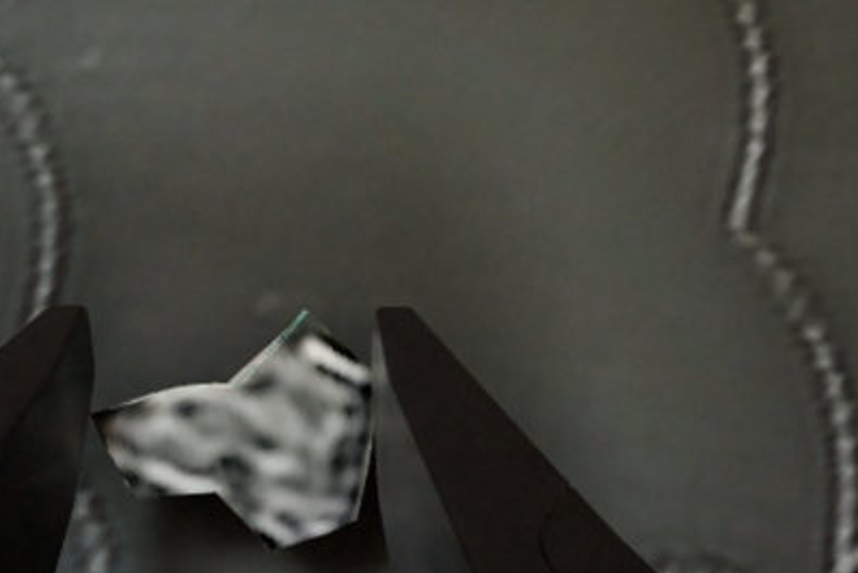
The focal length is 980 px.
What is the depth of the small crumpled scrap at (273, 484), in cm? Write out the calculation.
True span ≈ 2.0 cm
Endpoints: (226, 385), (300, 541)
Span in the image = √((300 − 226)² + (541 − 385)²) = 173 px
Depth = focal length × true span / span in the image = 980 × 2.0 / 173 = 11.3 cm
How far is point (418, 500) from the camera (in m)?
0.084
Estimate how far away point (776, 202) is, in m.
0.149
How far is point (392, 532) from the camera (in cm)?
9.7
